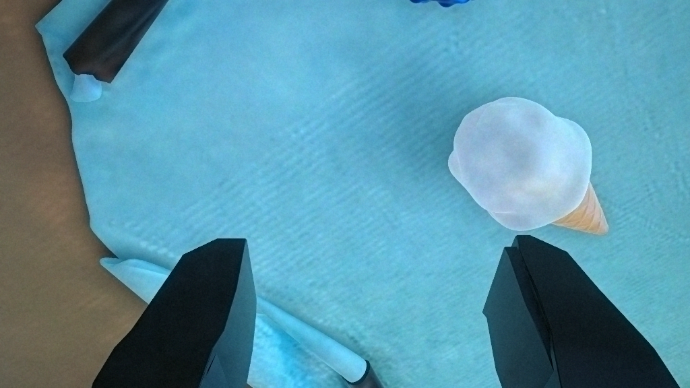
> From point <609, 230>, how far is the ice cream cone seen at <551, 170>? Round it.
3 inches
> please estimate depth for point <588, 211>
Round it.
7 inches
> How far apart, point to point, are point <668, 182> and point <100, 123>? Round it.
9 inches
> The ice cream cone seen at <551, 170> closer than 10 inches to the lens?
Yes
> depth of point <609, 230>
Round it.
8 inches
> the depth at point <668, 182>? Round it.
8 inches
> How far off is point <100, 123> from whoever took this picture? Round it.
7 inches
> Pick the nearer of point <583, 342> and point <176, 240>.
Point <583, 342>
